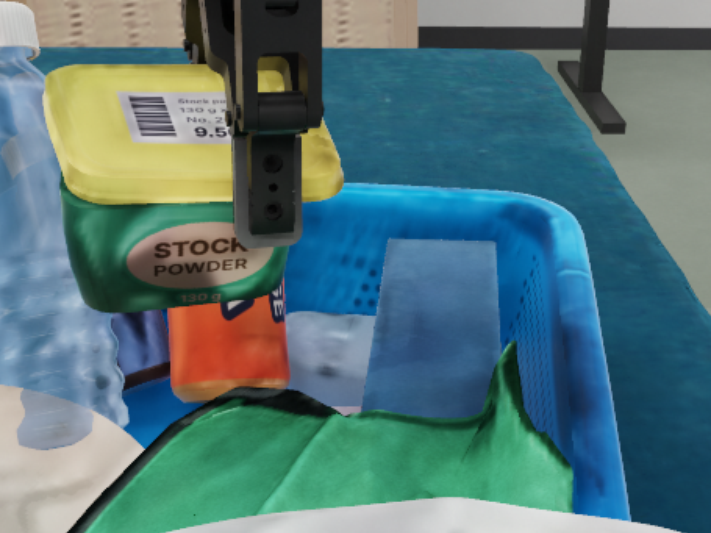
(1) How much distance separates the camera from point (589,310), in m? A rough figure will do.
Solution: 0.46 m.
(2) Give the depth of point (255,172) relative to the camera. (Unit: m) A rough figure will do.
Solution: 0.38 m.
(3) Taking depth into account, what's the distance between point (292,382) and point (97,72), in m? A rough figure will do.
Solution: 0.18 m.
